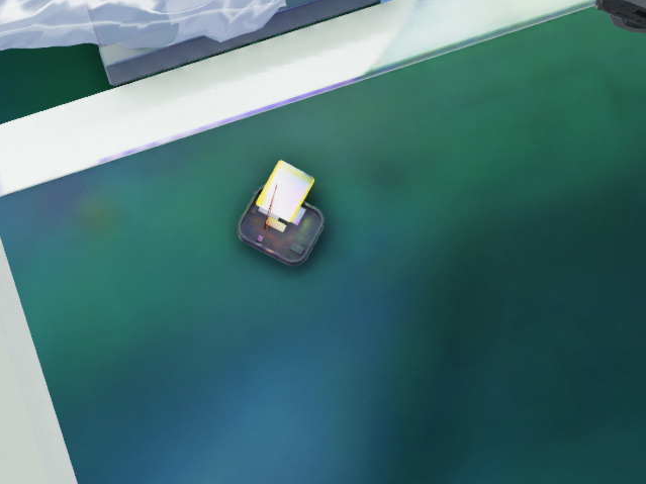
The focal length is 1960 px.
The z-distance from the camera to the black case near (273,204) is 1.3 m.
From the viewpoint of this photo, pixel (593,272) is 1.3 m away.
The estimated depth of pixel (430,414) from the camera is 1.3 m.
